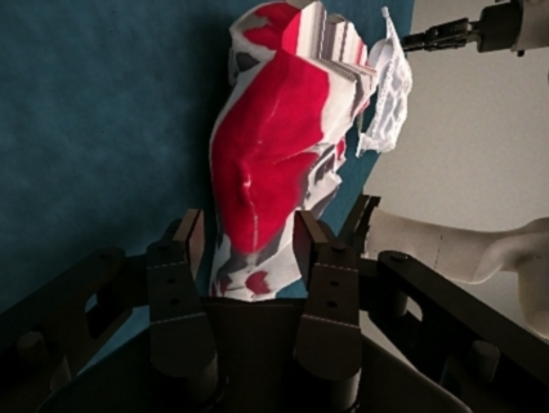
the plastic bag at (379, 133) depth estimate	19.5 inches
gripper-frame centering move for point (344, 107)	2.0 inches right and 2.2 inches up
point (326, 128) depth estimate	6.7 inches
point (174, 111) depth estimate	6.5 inches
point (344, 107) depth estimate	6.5 inches
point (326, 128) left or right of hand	right
